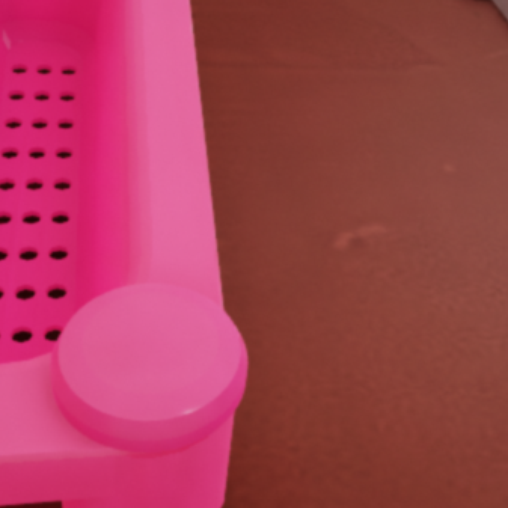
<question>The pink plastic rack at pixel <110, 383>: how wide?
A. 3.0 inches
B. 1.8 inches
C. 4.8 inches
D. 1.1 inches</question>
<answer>D</answer>
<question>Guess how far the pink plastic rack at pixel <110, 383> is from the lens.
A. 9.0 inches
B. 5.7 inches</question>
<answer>B</answer>
